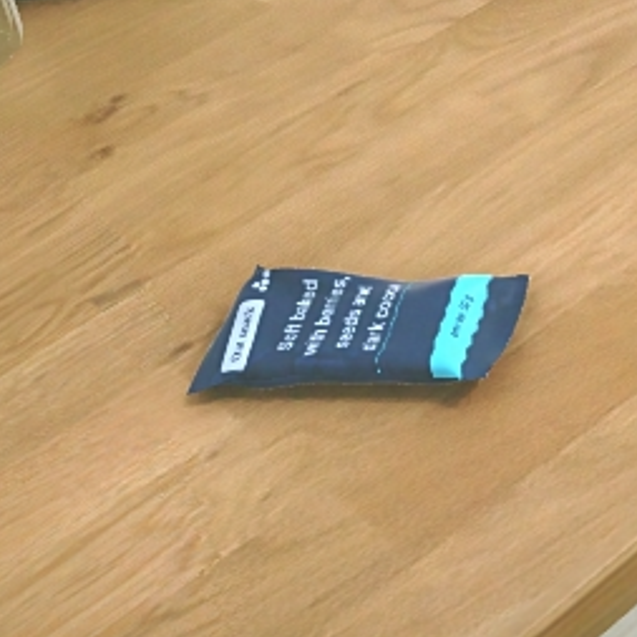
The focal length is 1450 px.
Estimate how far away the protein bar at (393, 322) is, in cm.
54.3
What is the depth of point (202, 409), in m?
0.53
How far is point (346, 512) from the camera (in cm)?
48.0
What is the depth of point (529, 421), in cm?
49.4
